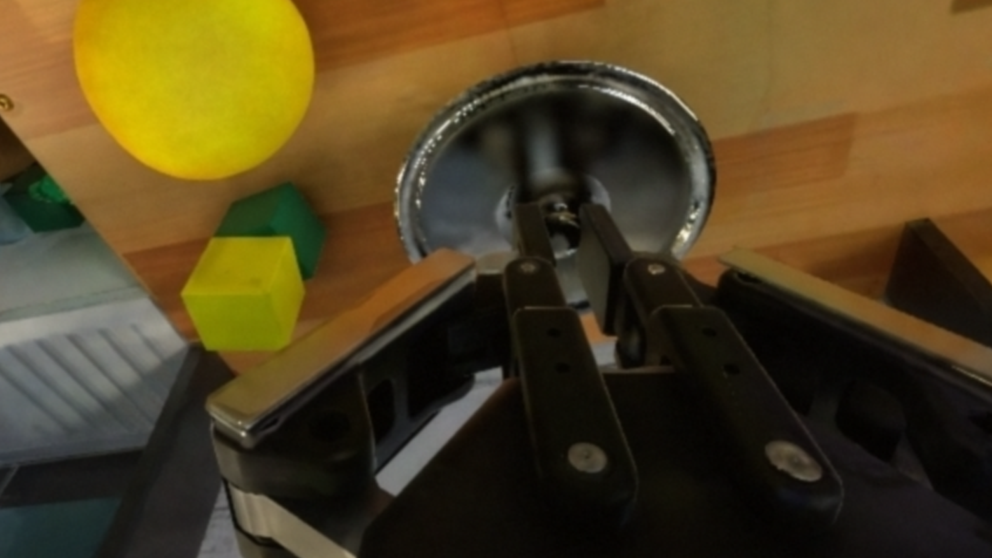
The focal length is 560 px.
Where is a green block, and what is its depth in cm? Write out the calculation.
Pixel: (267, 217)
Edges: (234, 200), (324, 244)
Apparent size = sqrt((324 - 234)^2 + (244 - 200)^2) = 100 px
True size: about 4.0 cm
Depth = focal length * true size / apparent size = 560 * 4.0 / 100 = 22.4 cm
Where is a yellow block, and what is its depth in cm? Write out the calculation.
Pixel: (257, 307)
Edges: (181, 293), (304, 293)
Apparent size = 304 - 181 = 123 px
True size: about 4.5 cm
Depth = focal length * true size / apparent size = 560 * 4.5 / 123 = 20.5 cm
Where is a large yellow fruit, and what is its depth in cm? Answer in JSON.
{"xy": [201, 40], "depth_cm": 14.2}
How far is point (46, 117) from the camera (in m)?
0.210
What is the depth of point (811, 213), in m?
0.236
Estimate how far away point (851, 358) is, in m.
0.102
